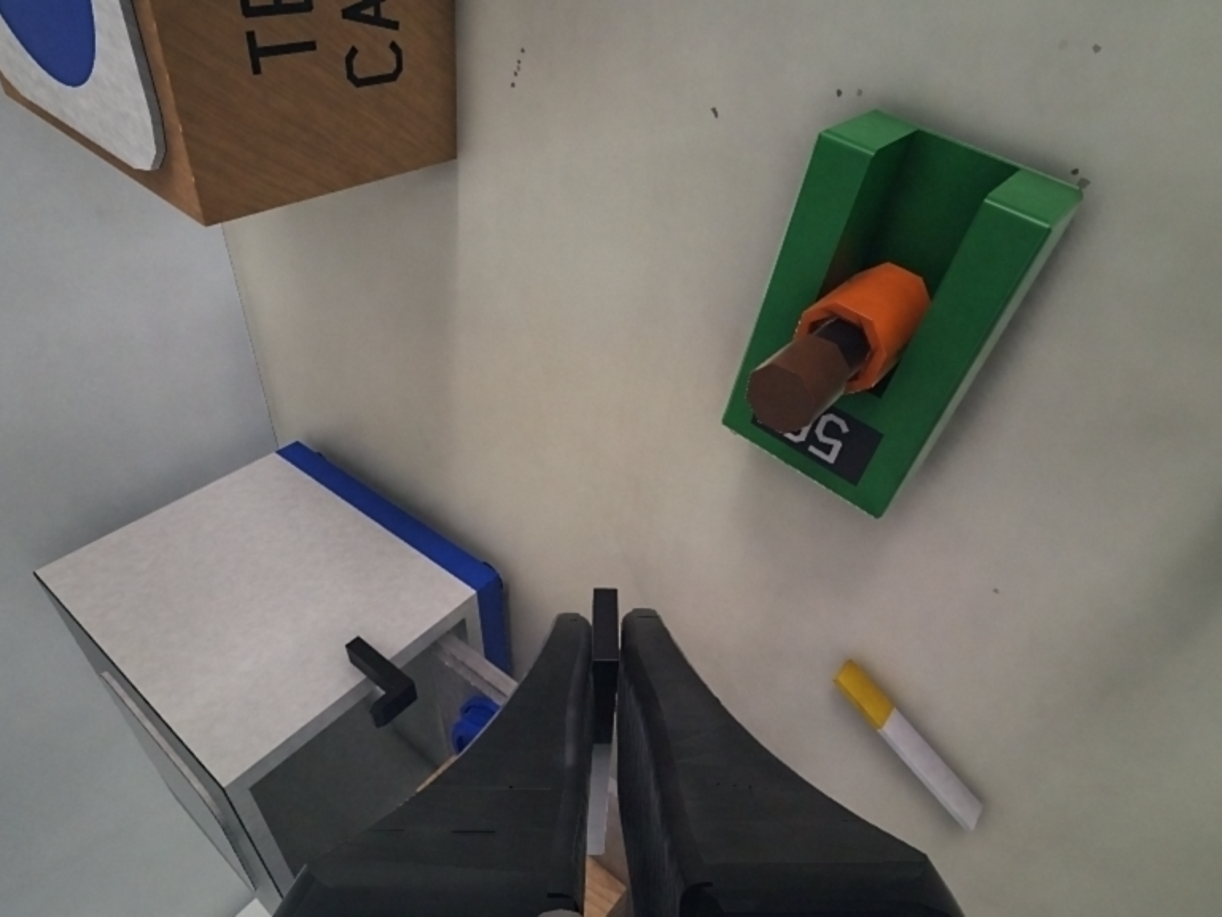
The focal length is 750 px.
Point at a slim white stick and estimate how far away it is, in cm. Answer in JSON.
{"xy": [936, 777], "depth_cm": 27.9}
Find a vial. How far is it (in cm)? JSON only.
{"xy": [825, 376], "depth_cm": 16.3}
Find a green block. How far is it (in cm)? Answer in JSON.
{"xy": [926, 207], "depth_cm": 19.1}
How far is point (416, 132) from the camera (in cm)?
27.7
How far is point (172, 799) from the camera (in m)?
0.66
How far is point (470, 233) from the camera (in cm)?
31.6
